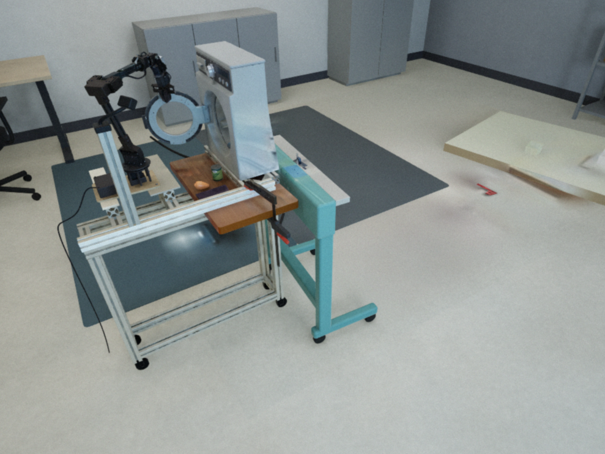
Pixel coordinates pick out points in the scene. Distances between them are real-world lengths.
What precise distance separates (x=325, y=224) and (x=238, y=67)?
0.617m

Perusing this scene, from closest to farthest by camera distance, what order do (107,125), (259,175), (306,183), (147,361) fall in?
(107,125), (306,183), (259,175), (147,361)

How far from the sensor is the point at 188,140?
177.3cm

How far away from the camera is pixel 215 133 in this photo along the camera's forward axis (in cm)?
175.7

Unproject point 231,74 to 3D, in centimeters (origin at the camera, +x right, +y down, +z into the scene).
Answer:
(-23.9, -51.3, 137.7)

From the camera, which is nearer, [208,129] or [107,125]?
[107,125]

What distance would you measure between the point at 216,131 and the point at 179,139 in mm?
160

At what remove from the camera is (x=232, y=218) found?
1.470m

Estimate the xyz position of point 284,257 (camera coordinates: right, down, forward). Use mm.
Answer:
(-91, 150, 2034)

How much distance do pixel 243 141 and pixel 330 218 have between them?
0.432 m

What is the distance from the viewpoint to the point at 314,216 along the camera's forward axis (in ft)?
4.897

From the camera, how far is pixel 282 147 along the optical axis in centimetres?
182.9

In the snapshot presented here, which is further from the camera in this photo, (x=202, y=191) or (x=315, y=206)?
(x=202, y=191)

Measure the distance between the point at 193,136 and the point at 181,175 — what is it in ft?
0.595

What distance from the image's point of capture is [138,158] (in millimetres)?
1435

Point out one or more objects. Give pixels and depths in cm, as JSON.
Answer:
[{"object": "washing machine door", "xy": [178, 130], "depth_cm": 173.1}]

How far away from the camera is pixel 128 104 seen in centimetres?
116.4

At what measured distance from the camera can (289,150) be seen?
1.802 metres
